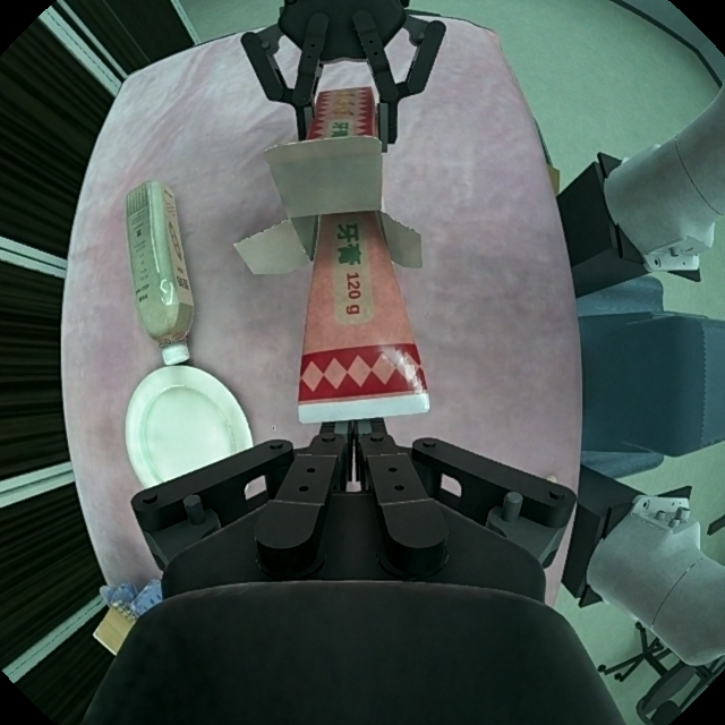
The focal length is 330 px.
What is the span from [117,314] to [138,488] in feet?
0.753

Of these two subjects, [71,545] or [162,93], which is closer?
[162,93]

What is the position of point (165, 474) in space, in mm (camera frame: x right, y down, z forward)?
(-239, 136, 332)

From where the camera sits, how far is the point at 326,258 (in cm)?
14.8

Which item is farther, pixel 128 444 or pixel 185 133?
pixel 185 133

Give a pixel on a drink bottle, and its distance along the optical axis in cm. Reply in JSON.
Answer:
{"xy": [154, 315], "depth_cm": 27.9}

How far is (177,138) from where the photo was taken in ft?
1.122

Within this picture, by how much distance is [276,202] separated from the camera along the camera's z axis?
33.5cm

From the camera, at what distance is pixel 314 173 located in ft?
0.356

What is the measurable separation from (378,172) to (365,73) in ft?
1.333

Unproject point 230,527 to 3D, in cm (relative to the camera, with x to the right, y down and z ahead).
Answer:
(-3.2, 3.9, 6.7)

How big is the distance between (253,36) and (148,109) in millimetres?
418

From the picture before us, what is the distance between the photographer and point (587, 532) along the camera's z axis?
34.0 cm

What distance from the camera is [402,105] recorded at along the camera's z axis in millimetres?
333

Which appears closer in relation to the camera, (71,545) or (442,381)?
(442,381)

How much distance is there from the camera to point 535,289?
325mm

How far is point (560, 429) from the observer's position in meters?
0.322

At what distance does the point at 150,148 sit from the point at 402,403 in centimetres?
52.1
